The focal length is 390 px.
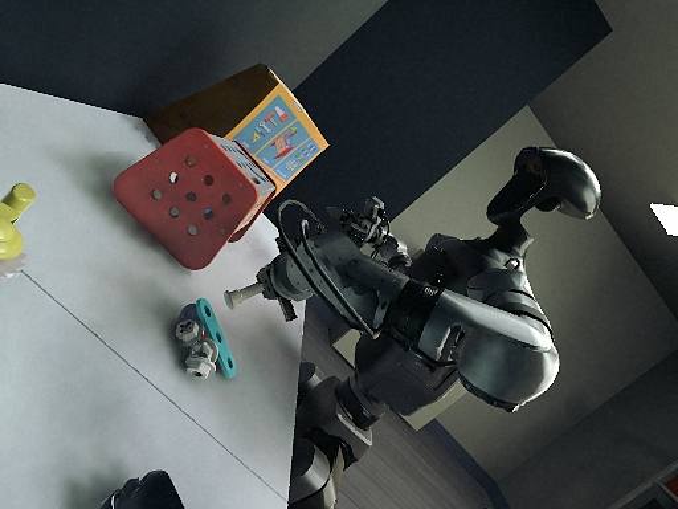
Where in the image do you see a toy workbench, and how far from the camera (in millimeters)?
[223,180], 561 millimeters

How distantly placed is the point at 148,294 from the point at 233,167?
209 mm

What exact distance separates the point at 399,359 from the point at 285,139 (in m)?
0.70

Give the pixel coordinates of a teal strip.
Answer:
(209,330)

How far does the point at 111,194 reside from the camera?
0.57 metres

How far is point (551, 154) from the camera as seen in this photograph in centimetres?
56.3

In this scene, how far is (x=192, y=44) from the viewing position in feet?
2.95

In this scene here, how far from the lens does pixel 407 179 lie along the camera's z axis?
2.35m

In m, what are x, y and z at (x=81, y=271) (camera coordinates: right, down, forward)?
(-0.263, 0.017, 0.400)

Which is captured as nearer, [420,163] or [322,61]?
[322,61]

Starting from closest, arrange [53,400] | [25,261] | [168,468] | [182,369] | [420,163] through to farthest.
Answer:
[53,400] < [168,468] < [25,261] < [182,369] < [420,163]

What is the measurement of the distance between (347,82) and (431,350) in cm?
215.4

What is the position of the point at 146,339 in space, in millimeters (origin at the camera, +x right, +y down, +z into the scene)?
(-200, 89, 406)

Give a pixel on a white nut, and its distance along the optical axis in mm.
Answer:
[200,365], 413 mm

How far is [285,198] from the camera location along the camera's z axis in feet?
7.66

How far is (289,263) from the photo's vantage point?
420 millimetres

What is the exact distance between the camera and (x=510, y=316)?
1.091 feet

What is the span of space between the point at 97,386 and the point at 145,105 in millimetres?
858

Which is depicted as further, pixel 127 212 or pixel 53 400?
pixel 127 212

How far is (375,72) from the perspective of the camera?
2204mm

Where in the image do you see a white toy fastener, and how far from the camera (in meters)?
[236,300], 0.527 meters
